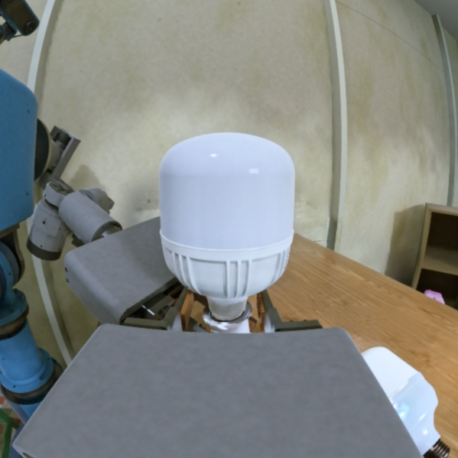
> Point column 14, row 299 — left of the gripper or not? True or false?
True.
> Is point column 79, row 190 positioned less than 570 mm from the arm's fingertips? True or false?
True.
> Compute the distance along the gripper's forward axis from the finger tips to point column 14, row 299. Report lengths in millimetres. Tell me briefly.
Approximately 80 mm.
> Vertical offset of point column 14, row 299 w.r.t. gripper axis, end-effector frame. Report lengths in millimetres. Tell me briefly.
Point column 14, row 299 is 91 mm down.
